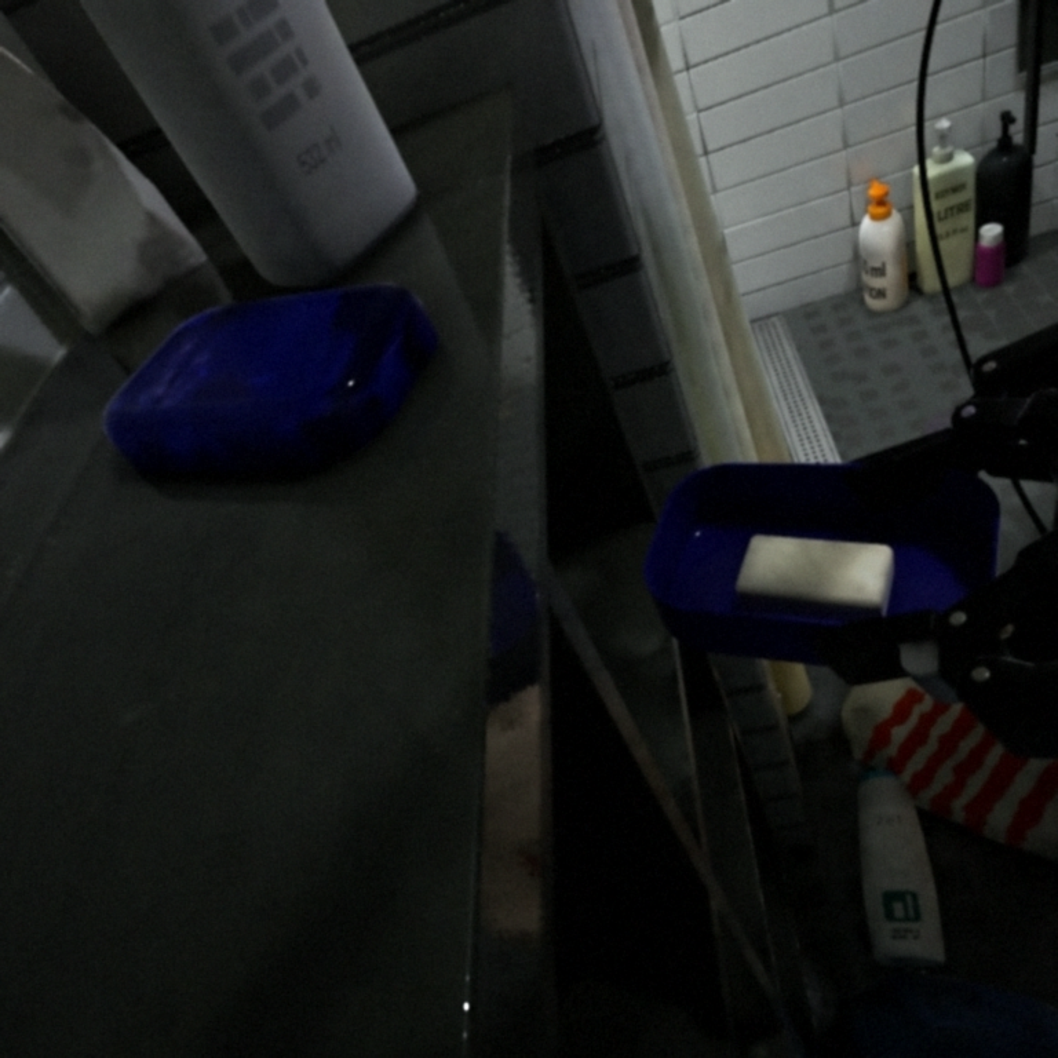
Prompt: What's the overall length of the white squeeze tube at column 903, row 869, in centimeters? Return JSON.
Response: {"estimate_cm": 20.7}

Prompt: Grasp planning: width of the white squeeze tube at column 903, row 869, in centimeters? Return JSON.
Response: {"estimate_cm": 7.1}

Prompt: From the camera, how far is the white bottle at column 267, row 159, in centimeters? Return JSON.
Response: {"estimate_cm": 29.1}

